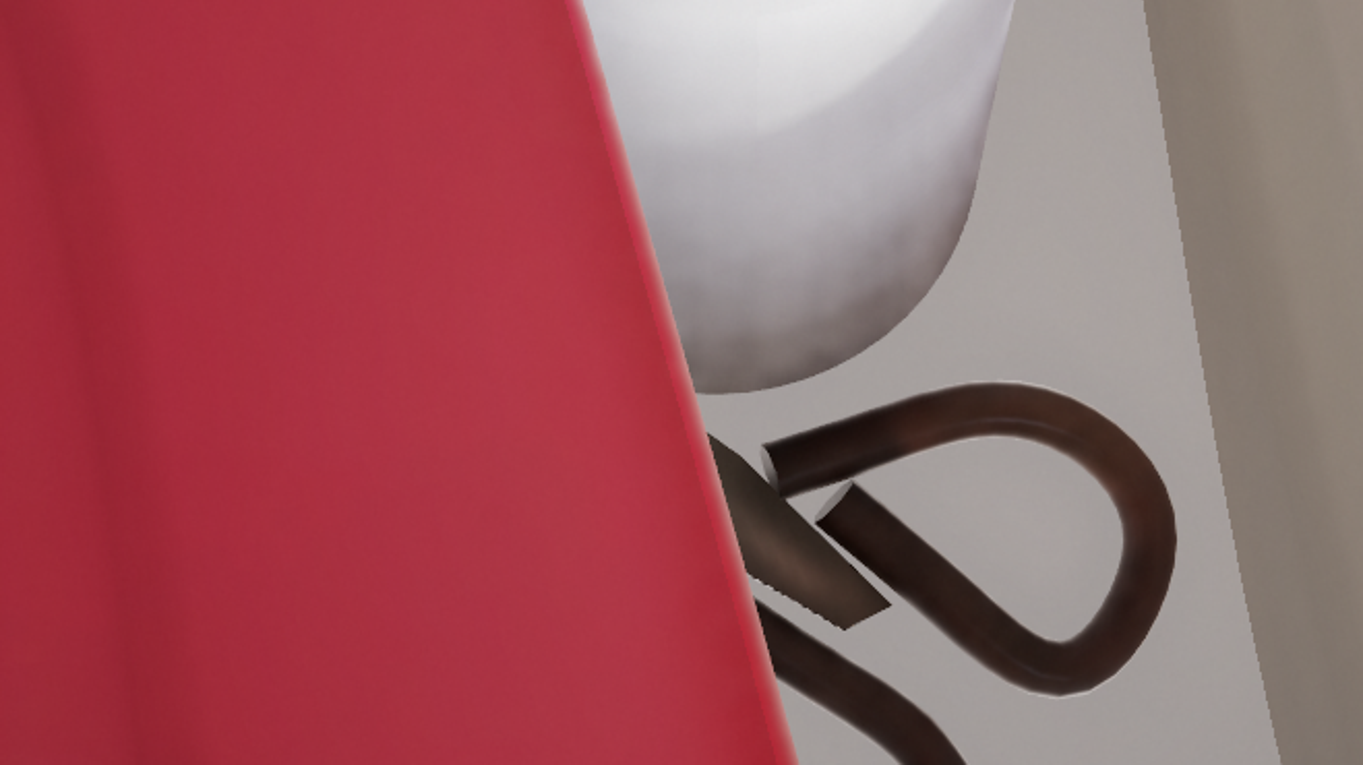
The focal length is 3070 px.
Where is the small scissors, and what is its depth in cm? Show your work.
Location: (859, 447)
Opposite edges: (761, 444), (1170, 585)
Span in pixels = √((1170 - 761)² + (585 - 444)²) = 433 px
Actual span ≈ 3.7 cm
Distance = focal length · actual span / span in pixels = 3070 · 3.7 / 433 = 26.2 cm
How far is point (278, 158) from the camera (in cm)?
10.8
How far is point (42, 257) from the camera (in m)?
0.108
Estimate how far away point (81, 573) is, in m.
0.106
